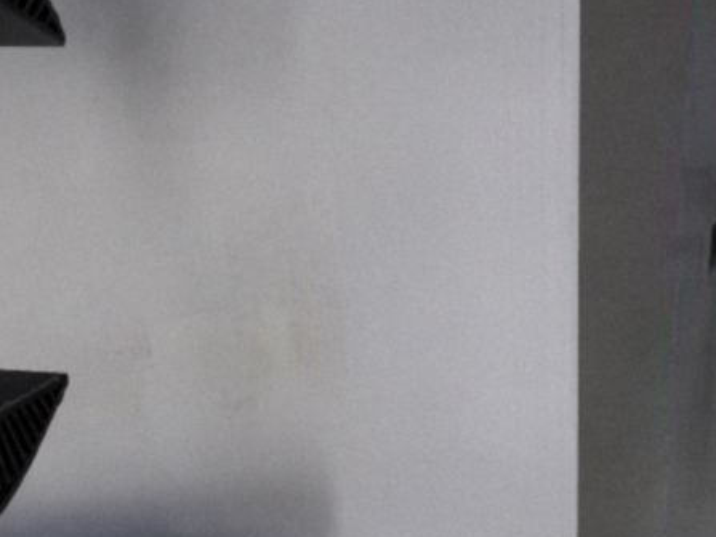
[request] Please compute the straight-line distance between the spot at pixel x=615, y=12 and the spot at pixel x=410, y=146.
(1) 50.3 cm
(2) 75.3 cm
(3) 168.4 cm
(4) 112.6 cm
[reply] 4
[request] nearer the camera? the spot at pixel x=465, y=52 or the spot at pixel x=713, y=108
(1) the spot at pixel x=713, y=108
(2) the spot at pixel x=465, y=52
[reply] 2
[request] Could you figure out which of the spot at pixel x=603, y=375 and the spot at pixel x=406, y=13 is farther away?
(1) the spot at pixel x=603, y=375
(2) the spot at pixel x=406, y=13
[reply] 1
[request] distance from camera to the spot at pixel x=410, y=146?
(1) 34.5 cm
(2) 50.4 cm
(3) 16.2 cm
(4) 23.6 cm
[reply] 1
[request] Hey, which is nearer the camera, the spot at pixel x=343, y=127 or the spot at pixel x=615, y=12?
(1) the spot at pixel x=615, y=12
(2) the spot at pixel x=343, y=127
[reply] 2
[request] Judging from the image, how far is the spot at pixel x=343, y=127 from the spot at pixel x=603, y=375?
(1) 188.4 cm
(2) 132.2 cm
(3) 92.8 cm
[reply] 2
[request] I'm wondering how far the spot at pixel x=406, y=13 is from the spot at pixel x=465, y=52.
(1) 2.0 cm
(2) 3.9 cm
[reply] 2
